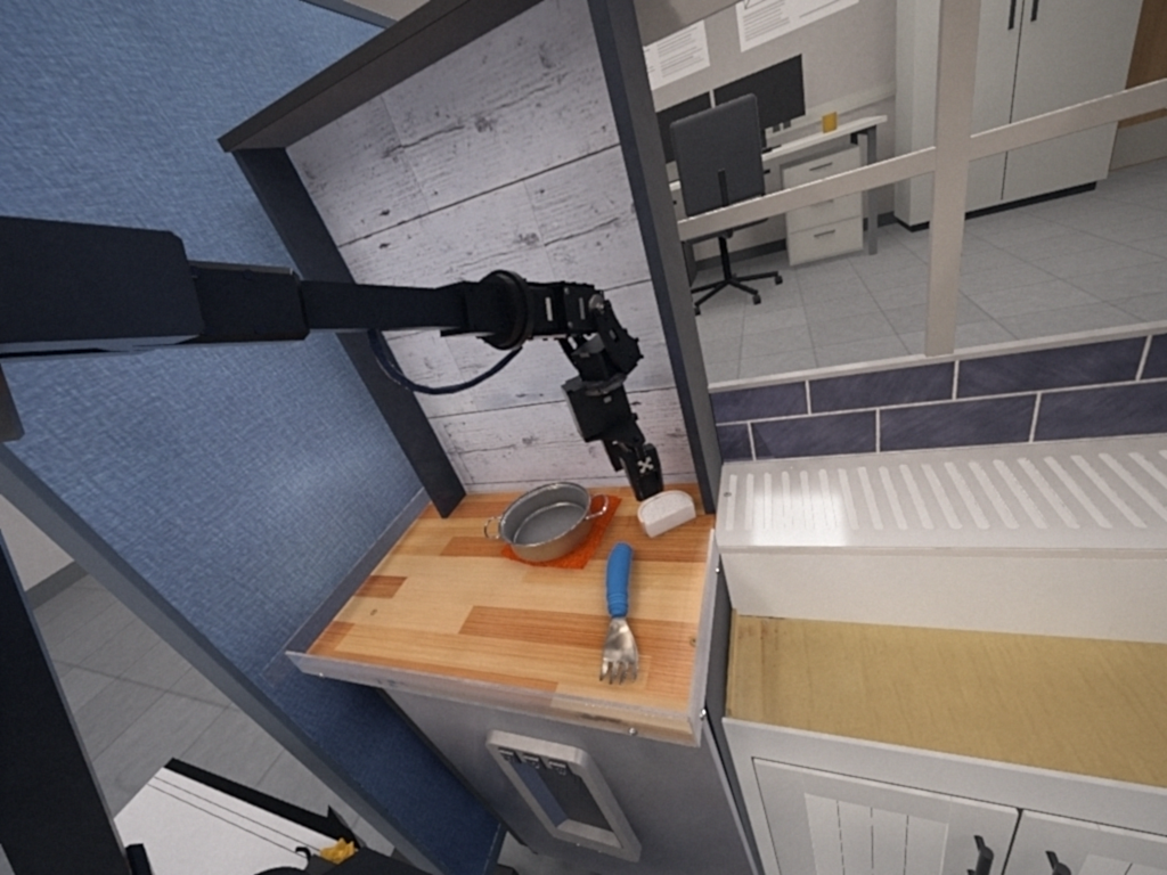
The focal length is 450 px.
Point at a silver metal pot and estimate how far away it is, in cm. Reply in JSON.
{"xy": [547, 526], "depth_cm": 51.3}
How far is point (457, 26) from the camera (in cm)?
32.5
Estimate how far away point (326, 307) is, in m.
0.195
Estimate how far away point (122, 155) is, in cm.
38.1
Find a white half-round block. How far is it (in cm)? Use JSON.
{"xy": [674, 505], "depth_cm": 46.2}
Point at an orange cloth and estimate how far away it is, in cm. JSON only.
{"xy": [598, 524], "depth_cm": 49.3}
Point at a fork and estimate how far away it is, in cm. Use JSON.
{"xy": [623, 651], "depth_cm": 35.5}
